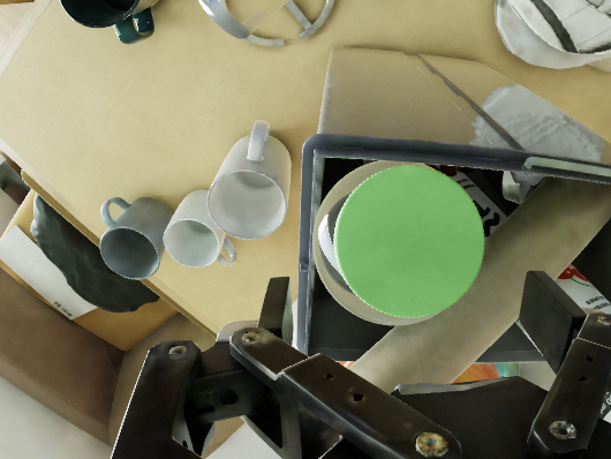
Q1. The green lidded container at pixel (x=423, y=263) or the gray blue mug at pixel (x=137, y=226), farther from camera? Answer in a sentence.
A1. When the green lidded container at pixel (x=423, y=263) and the gray blue mug at pixel (x=137, y=226) are compared by camera distance, the farther is the gray blue mug.

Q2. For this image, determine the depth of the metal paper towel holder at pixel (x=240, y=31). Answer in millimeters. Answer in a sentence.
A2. The metal paper towel holder at pixel (x=240, y=31) sits 220mm from the camera.

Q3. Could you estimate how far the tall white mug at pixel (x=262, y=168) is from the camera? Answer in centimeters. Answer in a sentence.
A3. The tall white mug at pixel (x=262, y=168) is at a depth of 47.4cm.

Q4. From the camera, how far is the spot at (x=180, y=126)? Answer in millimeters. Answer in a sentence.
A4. Seen from the camera, the spot at (x=180, y=126) lies at a depth of 568mm.

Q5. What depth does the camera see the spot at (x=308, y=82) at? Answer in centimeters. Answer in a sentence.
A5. The camera sees the spot at (x=308, y=82) at a depth of 53.3cm.

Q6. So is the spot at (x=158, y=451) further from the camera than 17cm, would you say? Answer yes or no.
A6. No

